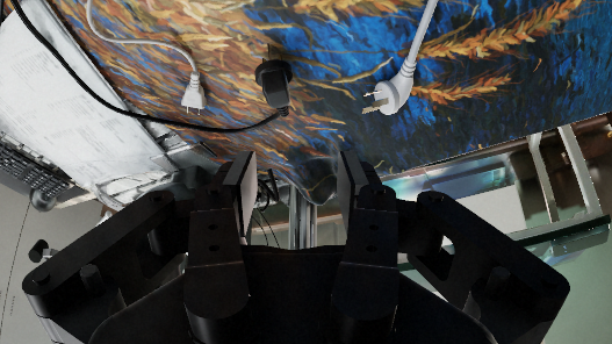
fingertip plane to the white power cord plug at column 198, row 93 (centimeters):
19
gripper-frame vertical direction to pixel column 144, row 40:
up
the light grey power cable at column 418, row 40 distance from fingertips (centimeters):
18
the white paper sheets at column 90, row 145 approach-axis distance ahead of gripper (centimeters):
26
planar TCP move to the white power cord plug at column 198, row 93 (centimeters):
left: 10, up: 0
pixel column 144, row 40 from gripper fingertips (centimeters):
20
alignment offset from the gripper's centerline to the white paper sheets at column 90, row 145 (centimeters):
left: 29, down: 8
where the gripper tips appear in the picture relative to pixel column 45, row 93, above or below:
below
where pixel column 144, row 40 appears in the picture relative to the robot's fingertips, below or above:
above
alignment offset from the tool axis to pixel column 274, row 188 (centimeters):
left: 3, down: 14
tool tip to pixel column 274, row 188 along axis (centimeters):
27
